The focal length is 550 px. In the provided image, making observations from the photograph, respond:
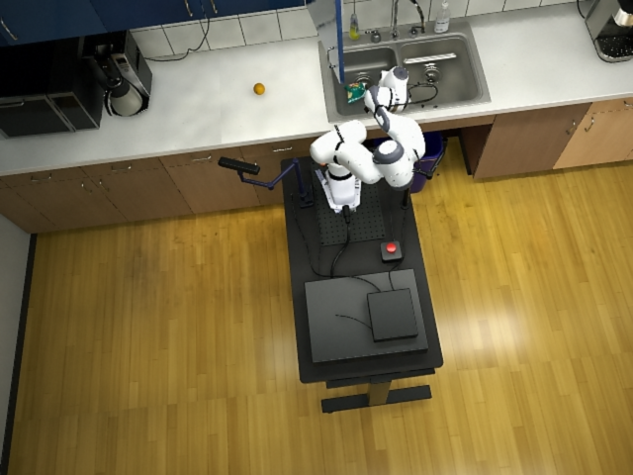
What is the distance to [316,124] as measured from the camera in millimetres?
2825

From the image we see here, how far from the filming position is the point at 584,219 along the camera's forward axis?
342.2 centimetres

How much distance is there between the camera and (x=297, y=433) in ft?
9.99

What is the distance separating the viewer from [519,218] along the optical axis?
3458 mm

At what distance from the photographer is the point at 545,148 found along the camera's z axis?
324.1 cm

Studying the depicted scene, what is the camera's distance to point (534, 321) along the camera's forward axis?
3193mm

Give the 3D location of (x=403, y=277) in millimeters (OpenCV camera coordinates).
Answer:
(370, 171, 2366)

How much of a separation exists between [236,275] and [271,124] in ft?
3.45

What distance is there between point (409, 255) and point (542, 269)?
48.88 inches

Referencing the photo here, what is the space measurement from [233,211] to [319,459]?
161.4cm

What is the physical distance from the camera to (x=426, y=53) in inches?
120.73

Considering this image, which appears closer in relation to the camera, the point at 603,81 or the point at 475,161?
the point at 603,81

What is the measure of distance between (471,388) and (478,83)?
164.4 cm

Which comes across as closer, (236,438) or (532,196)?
(236,438)

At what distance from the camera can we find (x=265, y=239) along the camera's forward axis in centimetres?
353.1

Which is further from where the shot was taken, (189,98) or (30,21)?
(189,98)

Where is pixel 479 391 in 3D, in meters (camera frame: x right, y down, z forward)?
(0.900, 0.850, 3.061)

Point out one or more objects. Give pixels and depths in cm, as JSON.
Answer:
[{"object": "steel coffee carafe", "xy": [133, 100], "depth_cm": 286.3}, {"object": "microwave door", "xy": [28, 111], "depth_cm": 271.2}, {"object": "low cabinet door", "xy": [218, 181], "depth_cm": 321.3}]
